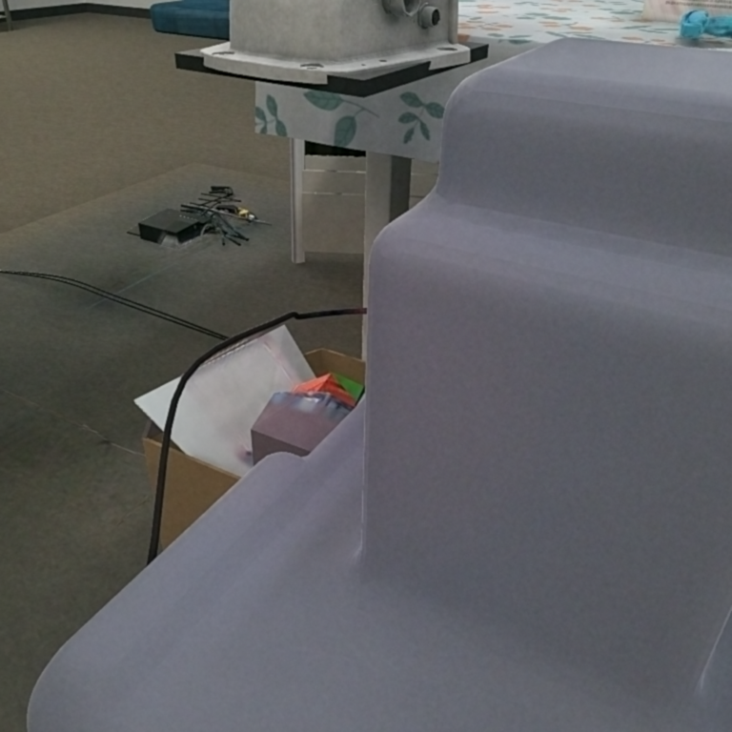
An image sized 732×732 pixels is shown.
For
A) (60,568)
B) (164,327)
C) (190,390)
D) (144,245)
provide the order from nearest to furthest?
(190,390)
(60,568)
(164,327)
(144,245)

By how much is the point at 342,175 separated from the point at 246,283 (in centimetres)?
37.0

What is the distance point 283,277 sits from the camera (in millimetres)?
1883

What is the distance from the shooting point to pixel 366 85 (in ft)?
1.56

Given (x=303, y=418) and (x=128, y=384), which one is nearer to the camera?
(x=303, y=418)

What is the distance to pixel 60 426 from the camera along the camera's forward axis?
1323mm

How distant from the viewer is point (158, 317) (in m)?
1.68

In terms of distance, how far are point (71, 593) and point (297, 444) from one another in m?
0.45

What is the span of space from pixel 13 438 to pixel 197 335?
1.506 ft

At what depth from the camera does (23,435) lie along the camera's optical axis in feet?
4.26

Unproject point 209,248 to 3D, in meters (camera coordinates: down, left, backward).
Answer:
(-0.335, 0.446, -2.038)

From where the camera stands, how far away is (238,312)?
5.630 ft

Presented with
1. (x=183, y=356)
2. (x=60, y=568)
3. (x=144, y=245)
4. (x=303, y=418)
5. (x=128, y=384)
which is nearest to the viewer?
(x=303, y=418)

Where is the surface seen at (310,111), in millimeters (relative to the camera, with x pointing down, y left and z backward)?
(-299, 65, -841)

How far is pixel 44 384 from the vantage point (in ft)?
4.72

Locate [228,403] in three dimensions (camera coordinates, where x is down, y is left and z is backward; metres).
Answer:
(0.050, 0.182, -0.947)

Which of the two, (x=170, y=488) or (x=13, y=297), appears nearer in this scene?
(x=170, y=488)

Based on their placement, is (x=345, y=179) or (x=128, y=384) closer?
(x=128, y=384)

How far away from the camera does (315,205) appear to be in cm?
186.4

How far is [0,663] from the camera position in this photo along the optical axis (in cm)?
90.6

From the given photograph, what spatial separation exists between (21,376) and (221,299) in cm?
49.9

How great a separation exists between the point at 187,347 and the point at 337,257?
591 millimetres

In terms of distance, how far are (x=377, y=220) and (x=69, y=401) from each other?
2.273 feet
